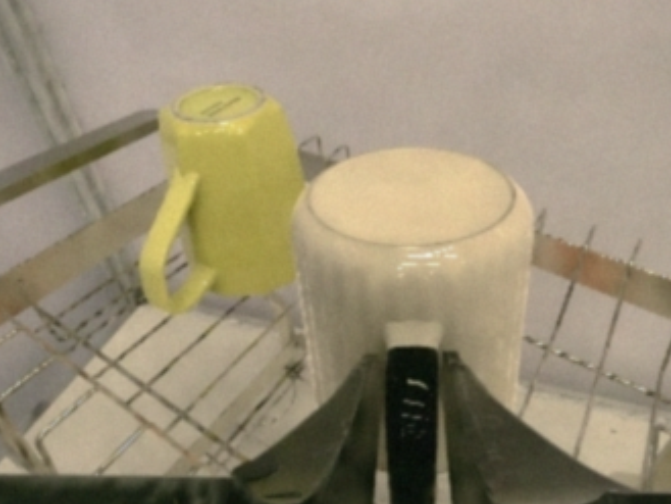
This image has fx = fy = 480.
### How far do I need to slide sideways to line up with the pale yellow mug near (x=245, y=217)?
9.0 centimetres left

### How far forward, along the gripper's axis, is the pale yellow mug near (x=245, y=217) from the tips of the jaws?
~12.0 centimetres

